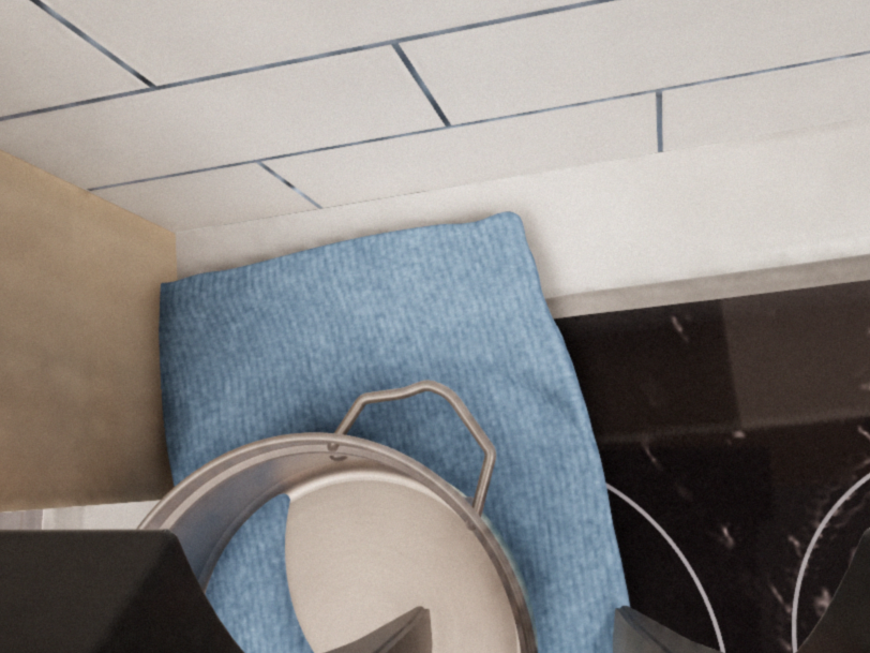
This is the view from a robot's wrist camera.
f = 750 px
Horizontal and vertical move so the jaws point at the spot at pixel x=632, y=128?
28 mm to the right and 80 mm up, roughly.
Exercise: find the lateral displacement from the fingertips to the metal pot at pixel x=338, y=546.
Should be 46 mm to the left.
What's the approach-axis offset to the metal pot from the fingertips?
Approximately 34 mm.
What distance is the spot at pixel x=632, y=128 from the camera at?
Roughly 188 mm from the viewpoint.
